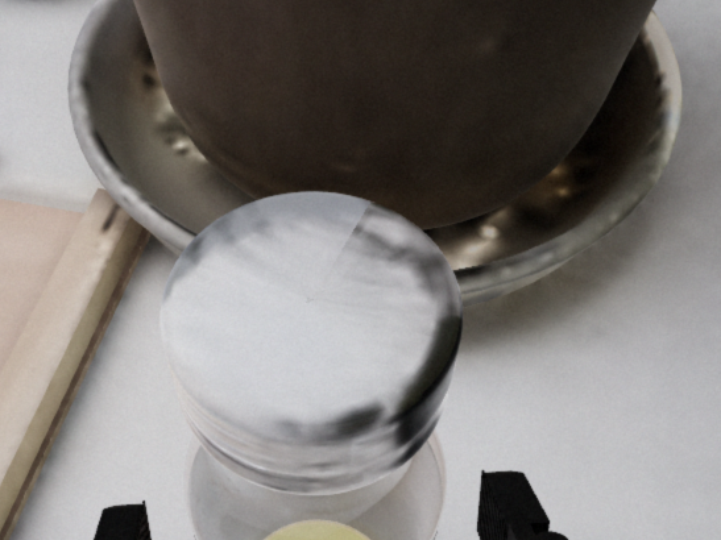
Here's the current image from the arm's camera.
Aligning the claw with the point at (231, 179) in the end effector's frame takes 23 mm to the left and 15 mm up.
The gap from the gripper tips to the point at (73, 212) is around 241 mm.
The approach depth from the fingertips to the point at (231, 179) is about 203 mm.
